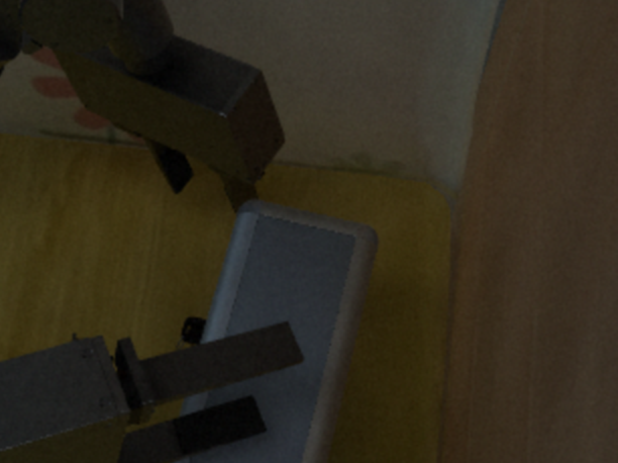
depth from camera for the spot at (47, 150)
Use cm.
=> 121.0
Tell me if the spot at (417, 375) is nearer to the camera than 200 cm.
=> yes
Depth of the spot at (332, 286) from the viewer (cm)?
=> 85.3
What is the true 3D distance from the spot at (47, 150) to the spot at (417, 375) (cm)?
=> 40.4
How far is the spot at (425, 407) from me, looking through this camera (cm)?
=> 112.3
